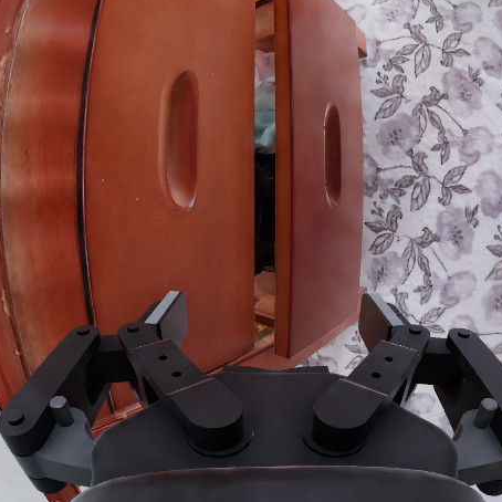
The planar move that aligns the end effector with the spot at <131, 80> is 9.0 cm to the left and 12.9 cm up.
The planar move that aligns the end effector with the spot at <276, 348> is 0.6 cm to the right and 9.1 cm down.
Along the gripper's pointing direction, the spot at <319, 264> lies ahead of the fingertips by 13.6 cm.
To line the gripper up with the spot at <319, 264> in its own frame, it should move 4.4 cm to the right and 1.9 cm down.
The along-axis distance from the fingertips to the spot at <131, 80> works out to 4.2 cm.
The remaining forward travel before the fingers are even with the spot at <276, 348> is 10.6 cm.
